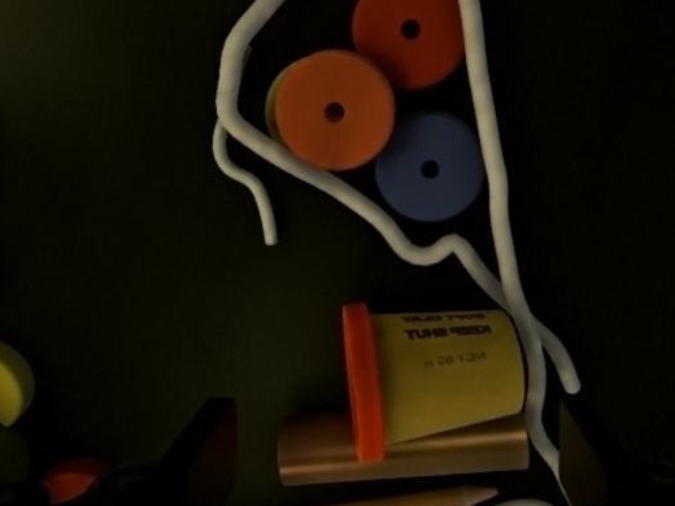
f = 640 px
Query: need width of the orange disc at pixel [355, 127]
(Unit: cm) No need to be exact. Reply in plain English.
Result: A gripper closing on the orange disc at pixel [355, 127] needs an opening of about 4 cm.
